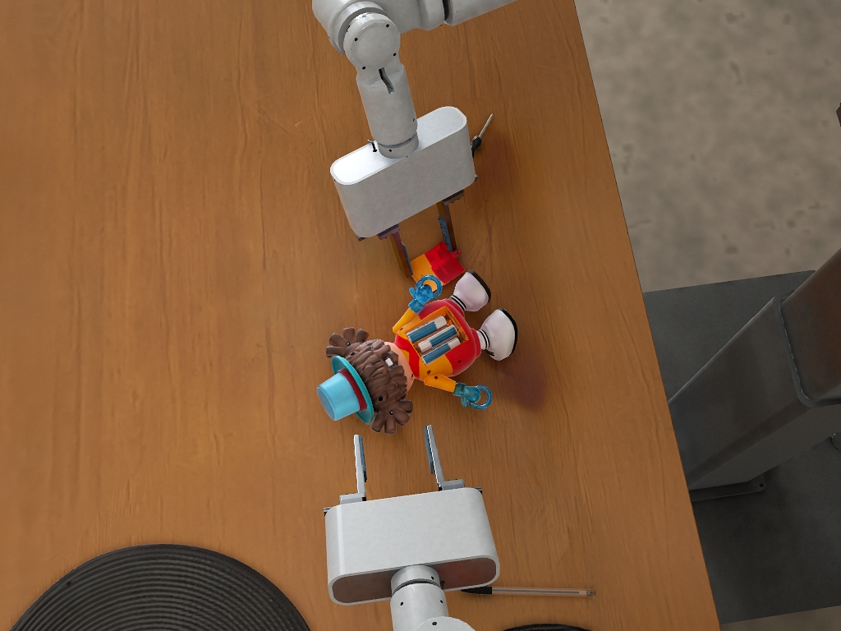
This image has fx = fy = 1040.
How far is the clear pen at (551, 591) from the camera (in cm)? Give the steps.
Actual size ≈ 11.3 cm
Edges: (492, 590), (592, 592)
Size in the image = √((592 − 492)² + (592 − 590)²) = 100 px
Depth = focal length × actual size / size in the image = 1040 × 11.3 / 100 = 117.5 cm
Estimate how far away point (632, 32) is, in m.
2.35
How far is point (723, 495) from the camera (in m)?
1.71
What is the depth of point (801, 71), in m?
2.33
